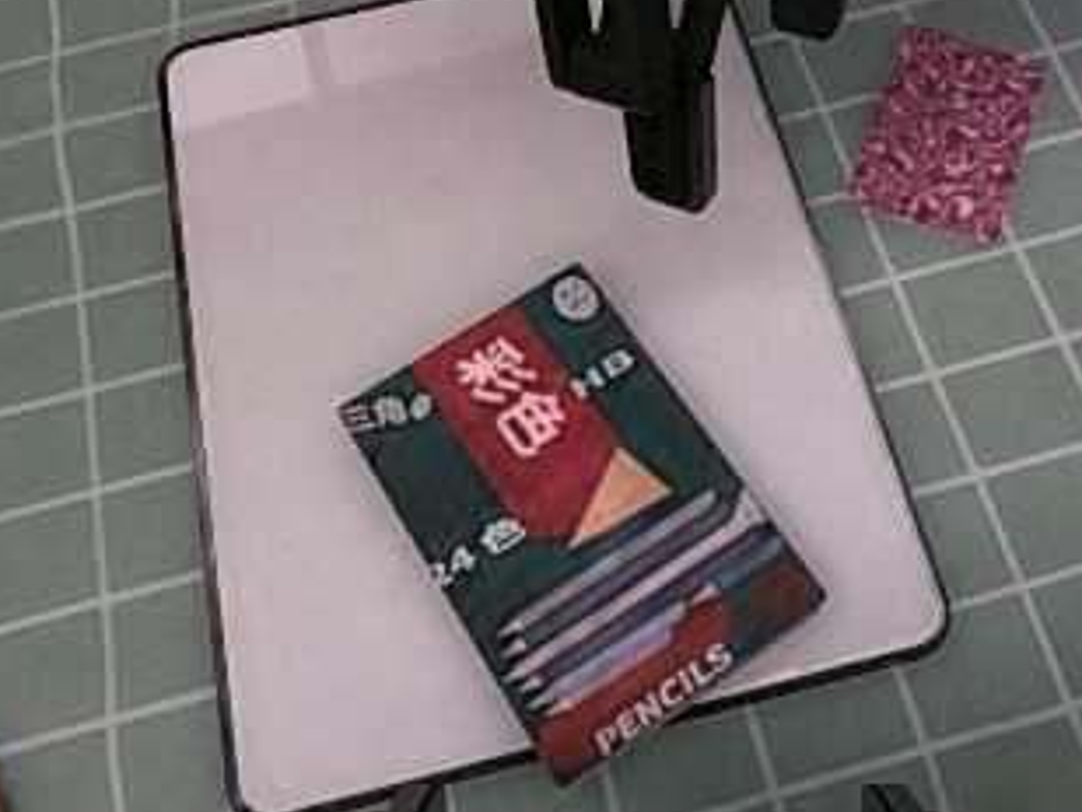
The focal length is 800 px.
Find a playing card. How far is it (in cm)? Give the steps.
Location: (915, 159)
Opposite edges: (875, 112), (1022, 157)
Span in pixels = √((1022 − 875)² + (157 − 112)²) = 154 px
Actual span ≈ 5.6 cm
Distance = focal length × actual span ÷ span in pixels = 800 × 5.6 ÷ 154 = 29.1 cm
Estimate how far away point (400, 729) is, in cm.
23.7
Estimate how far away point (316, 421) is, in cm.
26.6
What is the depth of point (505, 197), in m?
0.289
